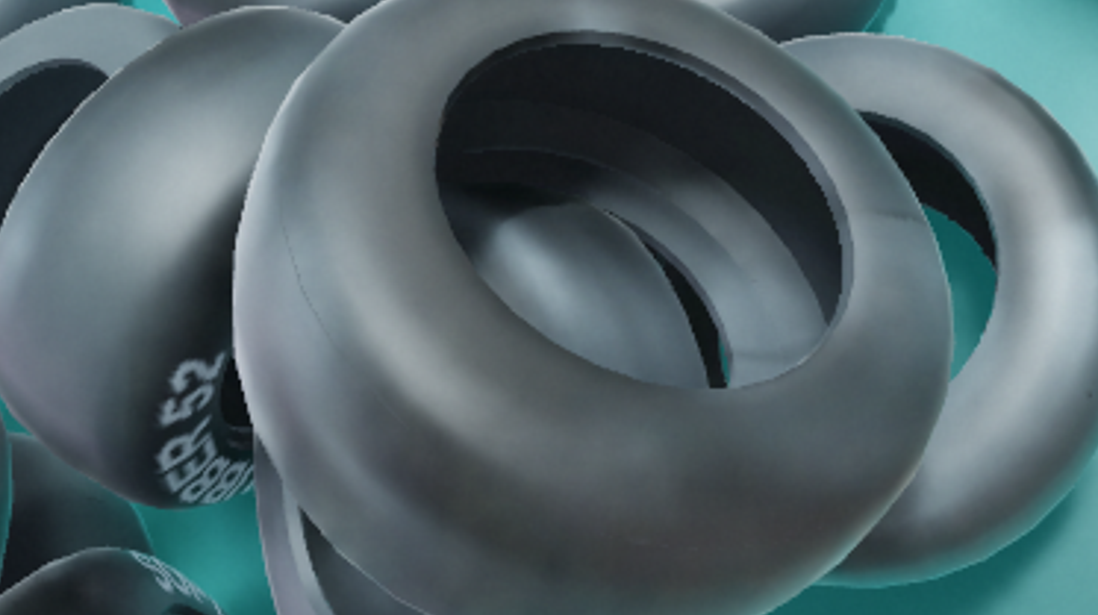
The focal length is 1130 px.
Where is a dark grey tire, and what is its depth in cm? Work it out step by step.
Pixel: (357, 239)
Opposite edges: (305, 71), (847, 552)
Size in the image = sqrt((847 - 305)^2 + (552 - 71)^2) = 725 px
True size ≈ 4.4 cm
Depth = focal length * true size / size in the image = 1130 * 4.4 / 725 = 6.9 cm
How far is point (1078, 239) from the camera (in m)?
0.091
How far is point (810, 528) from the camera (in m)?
0.065
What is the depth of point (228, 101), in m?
0.095
